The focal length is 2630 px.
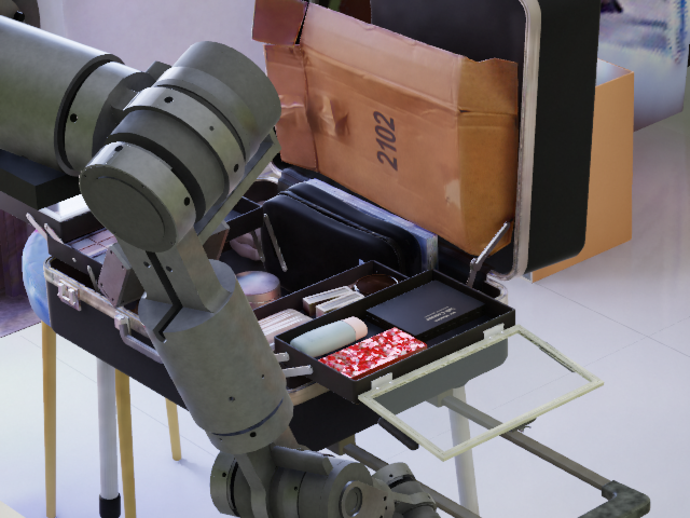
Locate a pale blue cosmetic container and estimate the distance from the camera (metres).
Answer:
[317, 341], 3.200 metres

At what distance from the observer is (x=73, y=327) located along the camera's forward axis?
3526 mm

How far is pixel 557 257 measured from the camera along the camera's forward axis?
11.343 ft

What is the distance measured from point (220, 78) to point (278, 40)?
1.260 meters

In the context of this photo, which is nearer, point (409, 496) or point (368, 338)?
point (409, 496)

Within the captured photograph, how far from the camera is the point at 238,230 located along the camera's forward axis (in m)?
3.574

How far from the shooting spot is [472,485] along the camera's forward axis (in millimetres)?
3546

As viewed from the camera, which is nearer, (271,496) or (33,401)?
(271,496)

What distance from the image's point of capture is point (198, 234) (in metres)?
2.406

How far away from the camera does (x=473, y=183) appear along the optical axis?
3378 millimetres

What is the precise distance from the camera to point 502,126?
3.347 m

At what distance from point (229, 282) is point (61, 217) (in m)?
1.121

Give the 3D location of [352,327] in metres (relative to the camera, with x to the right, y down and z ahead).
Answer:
(0.009, 0.084, 3.229)

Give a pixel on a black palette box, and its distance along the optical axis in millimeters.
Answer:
(441, 313), 3262 millimeters

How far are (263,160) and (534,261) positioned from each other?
1020 millimetres

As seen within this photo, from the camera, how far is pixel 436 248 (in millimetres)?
3488

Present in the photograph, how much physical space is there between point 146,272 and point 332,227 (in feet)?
3.651

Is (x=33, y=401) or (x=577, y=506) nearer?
(x=577, y=506)

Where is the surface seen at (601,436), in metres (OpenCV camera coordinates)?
(0.418, 0.290, 4.297)
